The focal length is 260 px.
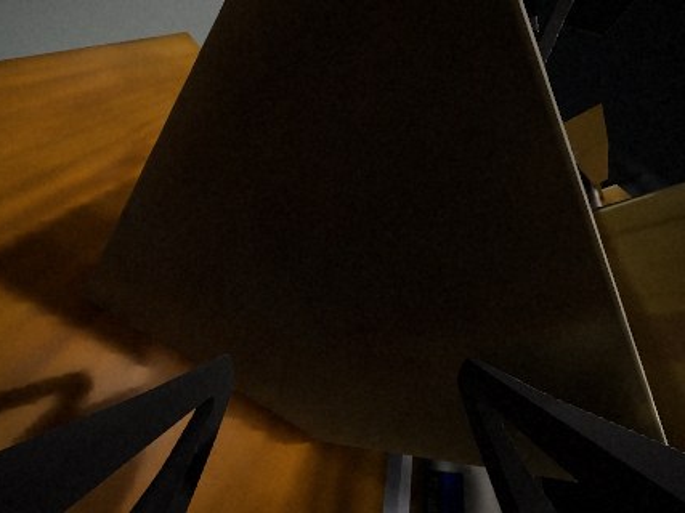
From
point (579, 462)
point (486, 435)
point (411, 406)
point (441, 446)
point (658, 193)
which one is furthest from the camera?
point (658, 193)

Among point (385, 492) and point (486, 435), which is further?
point (385, 492)

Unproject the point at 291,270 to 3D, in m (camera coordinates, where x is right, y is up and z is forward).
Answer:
(-0.018, -0.005, 0.090)

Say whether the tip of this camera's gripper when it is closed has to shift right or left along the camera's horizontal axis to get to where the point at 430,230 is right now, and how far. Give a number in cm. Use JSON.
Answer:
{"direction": "right", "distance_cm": 2.0}

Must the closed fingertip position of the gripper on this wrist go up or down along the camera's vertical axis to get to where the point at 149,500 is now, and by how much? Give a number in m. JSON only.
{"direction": "down", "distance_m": 0.022}

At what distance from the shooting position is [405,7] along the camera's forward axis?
0.125 ft

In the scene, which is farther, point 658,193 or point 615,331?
point 658,193

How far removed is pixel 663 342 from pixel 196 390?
369mm

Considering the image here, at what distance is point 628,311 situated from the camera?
0.834 feet

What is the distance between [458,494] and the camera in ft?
1.121

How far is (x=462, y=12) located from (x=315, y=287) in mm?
78

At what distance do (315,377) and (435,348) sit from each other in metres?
0.085

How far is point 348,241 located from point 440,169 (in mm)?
31

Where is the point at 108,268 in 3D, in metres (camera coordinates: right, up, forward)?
(-0.120, -0.006, 0.136)

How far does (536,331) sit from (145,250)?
148 millimetres

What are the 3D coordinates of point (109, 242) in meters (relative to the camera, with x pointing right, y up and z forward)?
(-0.103, 0.006, 0.117)

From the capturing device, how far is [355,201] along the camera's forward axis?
0.208 feet

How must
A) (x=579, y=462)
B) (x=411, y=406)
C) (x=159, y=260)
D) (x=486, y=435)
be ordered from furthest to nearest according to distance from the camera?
(x=411, y=406)
(x=159, y=260)
(x=486, y=435)
(x=579, y=462)

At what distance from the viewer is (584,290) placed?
0.060m

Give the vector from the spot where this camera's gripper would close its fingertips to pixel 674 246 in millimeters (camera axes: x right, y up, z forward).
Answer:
(355, 55, 161)

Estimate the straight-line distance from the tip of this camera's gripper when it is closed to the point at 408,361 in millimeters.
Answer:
27

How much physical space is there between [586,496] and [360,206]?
0.715 metres

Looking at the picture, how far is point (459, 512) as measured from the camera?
1.082 ft

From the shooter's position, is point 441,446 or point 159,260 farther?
point 441,446

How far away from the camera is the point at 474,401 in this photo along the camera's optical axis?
0.285 ft

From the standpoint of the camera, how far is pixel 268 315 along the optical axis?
0.117 metres

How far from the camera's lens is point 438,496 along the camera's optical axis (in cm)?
35.5
